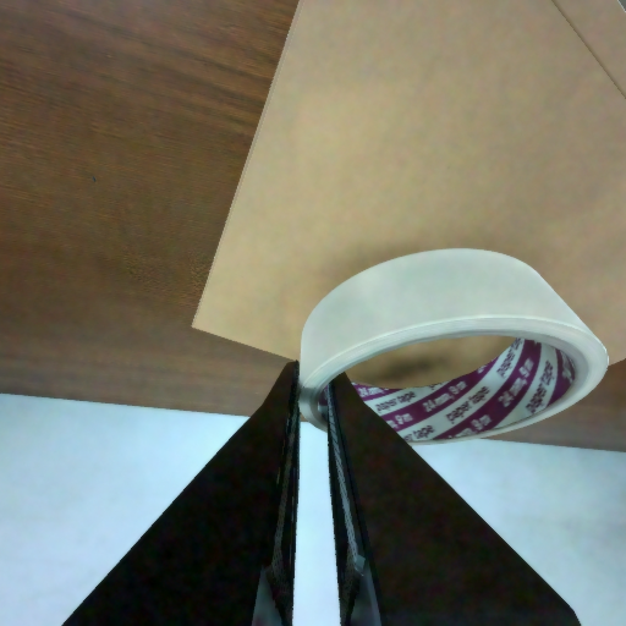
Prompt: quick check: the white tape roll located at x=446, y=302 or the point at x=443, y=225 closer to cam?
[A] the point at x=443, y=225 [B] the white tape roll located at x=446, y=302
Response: B

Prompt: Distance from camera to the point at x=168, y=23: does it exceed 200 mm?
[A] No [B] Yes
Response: A

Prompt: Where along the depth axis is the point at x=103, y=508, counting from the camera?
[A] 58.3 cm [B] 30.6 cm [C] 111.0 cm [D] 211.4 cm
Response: B

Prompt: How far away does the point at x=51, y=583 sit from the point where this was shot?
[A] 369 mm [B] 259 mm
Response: B

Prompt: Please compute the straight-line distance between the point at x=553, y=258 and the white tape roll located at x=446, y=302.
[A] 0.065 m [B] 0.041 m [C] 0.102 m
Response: A

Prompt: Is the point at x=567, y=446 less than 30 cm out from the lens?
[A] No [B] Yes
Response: A

